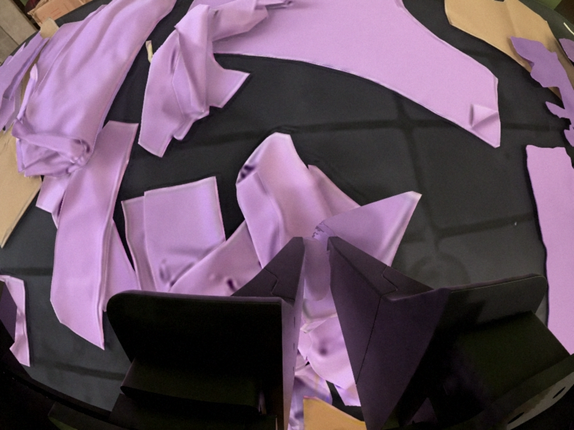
What is the distance between the camera and pixel (x=328, y=251), in m?
0.102 metres
What's the camera's distance to the long purple strip located at (x=89, y=199), in m?
0.172 metres
Give the depth of the ragged purple scrap located at (x=549, y=70) relative to the camera. I need it in m.
0.176 metres
How much is the distance from pixel (x=334, y=44) to pixel (x=264, y=279), in m?
0.209 metres
Ranking pixel (x=361, y=403) and the crumpled purple offcut located at (x=179, y=104) by distance from the camera, which comes out farther?
the crumpled purple offcut located at (x=179, y=104)
